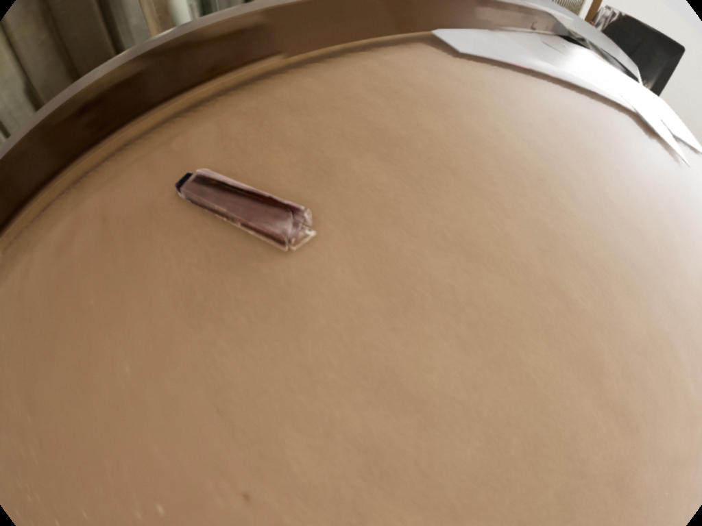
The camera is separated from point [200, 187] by 18.7 cm.
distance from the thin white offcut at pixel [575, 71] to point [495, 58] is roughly 23.0 cm
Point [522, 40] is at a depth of 39.4 cm.
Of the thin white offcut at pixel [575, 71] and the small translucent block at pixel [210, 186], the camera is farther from the thin white offcut.
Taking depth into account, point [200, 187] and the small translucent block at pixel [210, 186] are 0.8 cm apart.
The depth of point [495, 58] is 33.7 cm.
